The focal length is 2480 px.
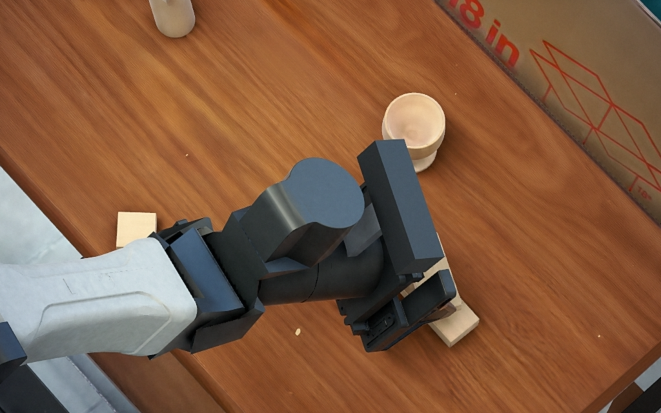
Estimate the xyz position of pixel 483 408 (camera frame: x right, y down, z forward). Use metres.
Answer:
(0.115, 0.151, 1.858)

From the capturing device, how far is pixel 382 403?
1.857m

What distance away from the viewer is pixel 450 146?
76.13 inches

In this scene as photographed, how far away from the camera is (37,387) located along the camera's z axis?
1887 millimetres

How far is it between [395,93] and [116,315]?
0.449 metres

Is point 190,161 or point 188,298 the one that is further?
point 190,161

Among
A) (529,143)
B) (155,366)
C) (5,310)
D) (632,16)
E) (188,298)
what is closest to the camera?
(5,310)

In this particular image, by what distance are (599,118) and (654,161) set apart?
0.058 meters

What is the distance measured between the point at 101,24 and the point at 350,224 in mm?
396

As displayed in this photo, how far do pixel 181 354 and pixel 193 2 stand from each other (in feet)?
0.954

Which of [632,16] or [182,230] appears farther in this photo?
[632,16]

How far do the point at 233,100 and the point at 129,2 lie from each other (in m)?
0.118

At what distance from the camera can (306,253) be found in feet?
5.478

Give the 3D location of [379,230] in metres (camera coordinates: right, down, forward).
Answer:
(0.033, 0.017, 1.700)

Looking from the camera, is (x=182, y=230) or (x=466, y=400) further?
(x=466, y=400)

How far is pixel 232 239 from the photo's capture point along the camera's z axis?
1.676 metres

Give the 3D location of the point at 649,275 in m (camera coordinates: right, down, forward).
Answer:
(0.244, 0.053, 1.900)

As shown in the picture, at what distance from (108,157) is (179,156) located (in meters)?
0.055

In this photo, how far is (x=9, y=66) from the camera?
1947mm

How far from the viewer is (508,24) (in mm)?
1948

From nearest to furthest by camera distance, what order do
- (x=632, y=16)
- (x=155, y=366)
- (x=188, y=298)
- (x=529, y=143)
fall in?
(x=188, y=298)
(x=632, y=16)
(x=529, y=143)
(x=155, y=366)

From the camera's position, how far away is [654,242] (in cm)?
191.0

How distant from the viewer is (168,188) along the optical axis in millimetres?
1914
